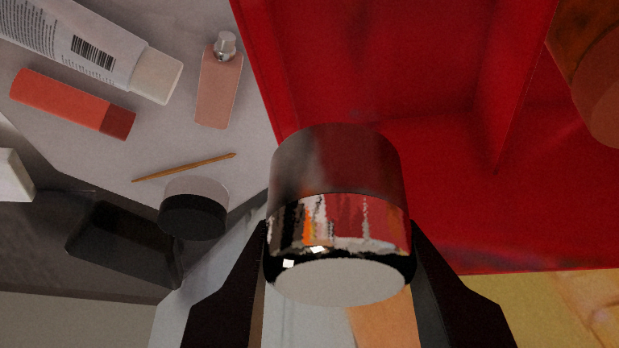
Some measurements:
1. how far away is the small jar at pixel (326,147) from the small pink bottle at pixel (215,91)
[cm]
Just about 27.2 cm.
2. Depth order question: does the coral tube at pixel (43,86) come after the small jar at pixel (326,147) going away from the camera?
Yes
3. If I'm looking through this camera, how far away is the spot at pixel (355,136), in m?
0.107 m from the camera.
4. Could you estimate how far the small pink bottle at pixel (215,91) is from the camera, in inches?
Approximately 13.9 in.
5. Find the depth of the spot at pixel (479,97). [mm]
Looks like 186 mm.
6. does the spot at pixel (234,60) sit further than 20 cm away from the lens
Yes
